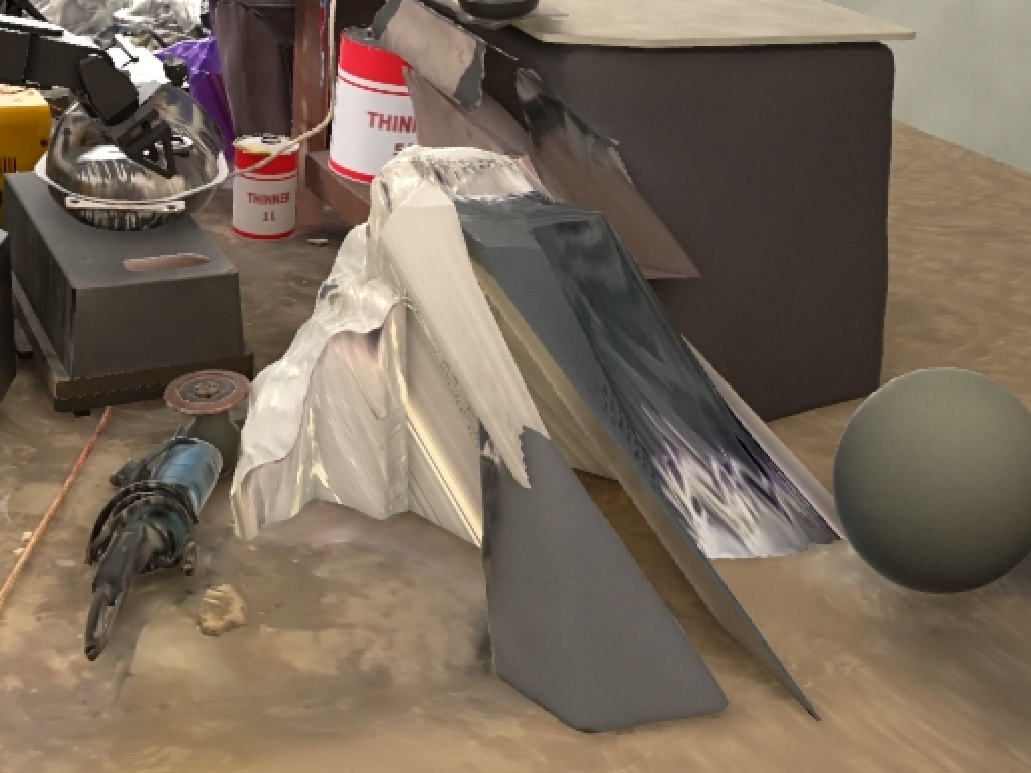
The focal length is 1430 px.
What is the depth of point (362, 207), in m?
2.424
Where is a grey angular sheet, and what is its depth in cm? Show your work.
Pixel: (585, 611)
Edge pixels: (490, 640), (624, 547)
Span in the image = √((624 - 490)² + (640 - 547)²) = 163 px
True span ≈ 17.6 cm
Depth = focal length · true span / span in the image = 1430 · 17.6 / 163 = 154.4 cm
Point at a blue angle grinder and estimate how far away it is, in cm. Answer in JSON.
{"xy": [197, 456], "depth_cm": 174.4}
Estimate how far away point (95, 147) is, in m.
2.079
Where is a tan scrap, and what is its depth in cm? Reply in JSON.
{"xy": [216, 601], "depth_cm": 160.0}
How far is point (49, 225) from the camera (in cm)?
206.5
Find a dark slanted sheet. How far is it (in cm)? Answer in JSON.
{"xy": [732, 486], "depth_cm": 181.0}
